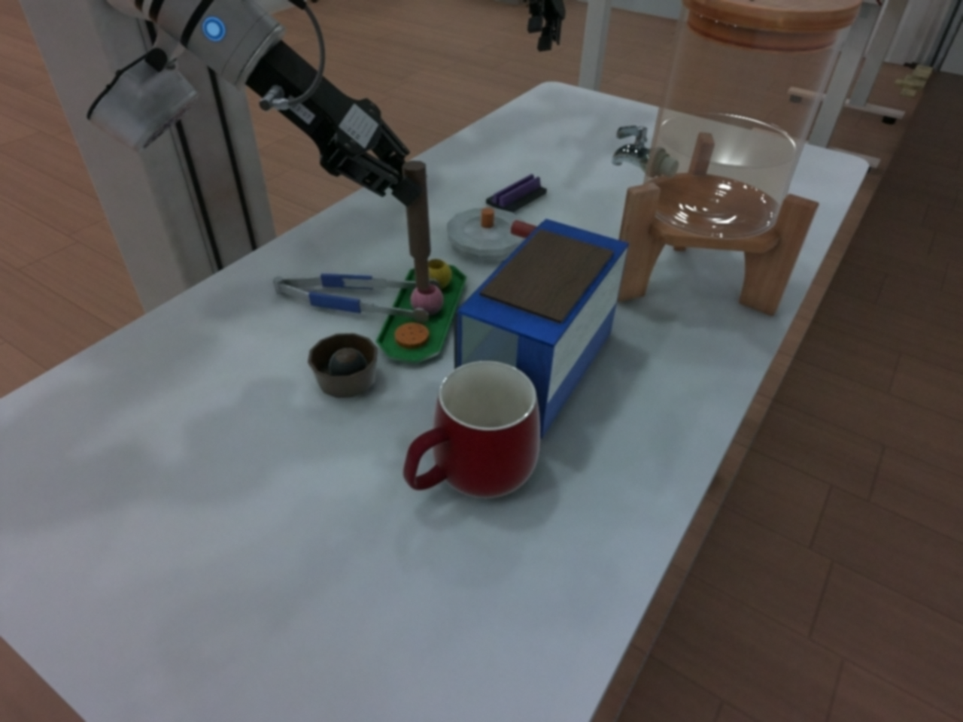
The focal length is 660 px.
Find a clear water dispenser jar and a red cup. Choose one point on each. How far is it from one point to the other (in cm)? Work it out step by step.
Clear water dispenser jar: at (715, 181), depth ~ 64.1 cm
Red cup: at (466, 441), depth ~ 51.2 cm
Gap in the image plane ~ 33.5 cm
Depth gap = 64.1 - 51.2 = 12.9 cm
Distance = sqrt(gap in the image plane**2 + depth gap**2) = sqrt(33.5**2 + 12.9**2) = 35.9 cm
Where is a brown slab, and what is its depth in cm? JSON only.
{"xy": [541, 268], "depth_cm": 60.8}
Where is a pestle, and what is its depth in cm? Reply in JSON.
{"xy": [420, 256], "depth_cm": 57.6}
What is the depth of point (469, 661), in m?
0.460
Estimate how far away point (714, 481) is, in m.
1.509
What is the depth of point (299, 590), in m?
0.496
